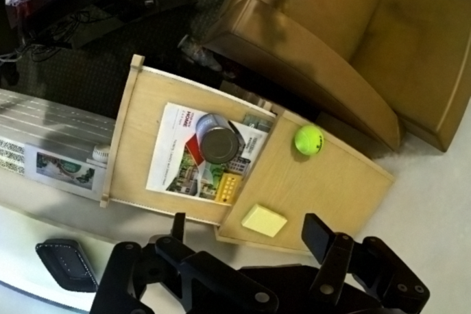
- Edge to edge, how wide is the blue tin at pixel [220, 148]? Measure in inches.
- About 2.7 inches.
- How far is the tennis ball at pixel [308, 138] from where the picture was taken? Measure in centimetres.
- Depth: 43.7 centimetres.
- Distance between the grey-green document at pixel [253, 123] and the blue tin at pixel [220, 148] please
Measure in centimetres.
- Around 14.5 centimetres.
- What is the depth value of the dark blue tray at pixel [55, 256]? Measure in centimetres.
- Roughly 55.5 centimetres.
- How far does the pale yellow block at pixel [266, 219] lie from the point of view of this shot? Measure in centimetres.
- The depth is 59.3 centimetres.
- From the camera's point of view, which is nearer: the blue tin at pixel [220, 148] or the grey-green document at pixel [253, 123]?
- Looks like the blue tin.
